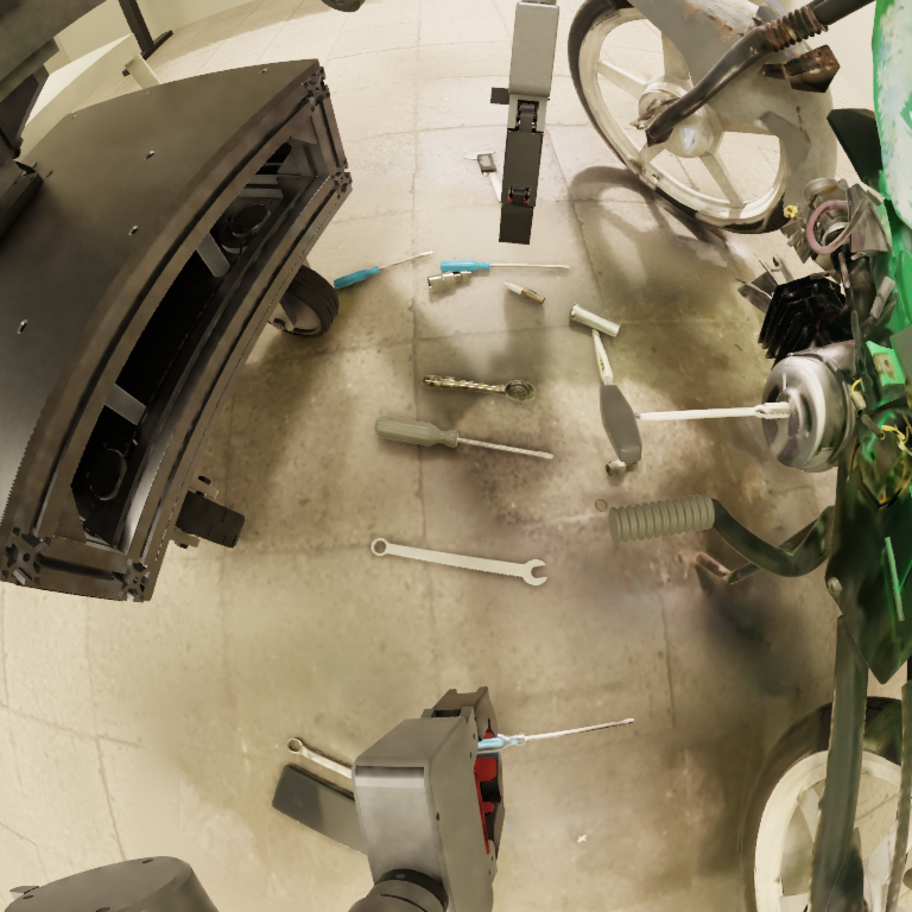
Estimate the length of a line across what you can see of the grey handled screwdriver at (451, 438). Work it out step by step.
True size ≈ 23.7 cm
Endpoints: (375, 425), (553, 456)
Size in pixels = √((553 − 375)² + (456 − 425)²) = 181 px
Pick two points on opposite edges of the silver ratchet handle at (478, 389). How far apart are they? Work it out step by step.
True size ≈ 15.4 cm
Endpoints: (424, 386), (535, 393)
Size in pixels = √((535 − 424)² + (393 − 386)²) = 111 px
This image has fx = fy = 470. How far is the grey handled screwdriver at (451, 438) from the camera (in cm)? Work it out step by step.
Distance from the camera = focal length × true size ÷ size in pixels = 470 × 23.7 ÷ 181 = 61.5 cm
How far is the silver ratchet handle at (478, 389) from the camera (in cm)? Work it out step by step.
Distance from the camera = focal length × true size ÷ size in pixels = 470 × 15.4 ÷ 111 = 65.2 cm
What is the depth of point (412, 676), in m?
0.524
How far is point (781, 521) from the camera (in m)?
0.595
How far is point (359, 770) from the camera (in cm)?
20.2
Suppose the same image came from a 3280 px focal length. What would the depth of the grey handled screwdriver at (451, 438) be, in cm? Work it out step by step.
Distance from the camera = focal length × true size ÷ size in pixels = 3280 × 23.7 ÷ 181 = 429.5 cm
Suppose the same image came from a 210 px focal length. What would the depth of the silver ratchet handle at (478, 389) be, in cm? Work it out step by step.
Distance from the camera = focal length × true size ÷ size in pixels = 210 × 15.4 ÷ 111 = 29.1 cm
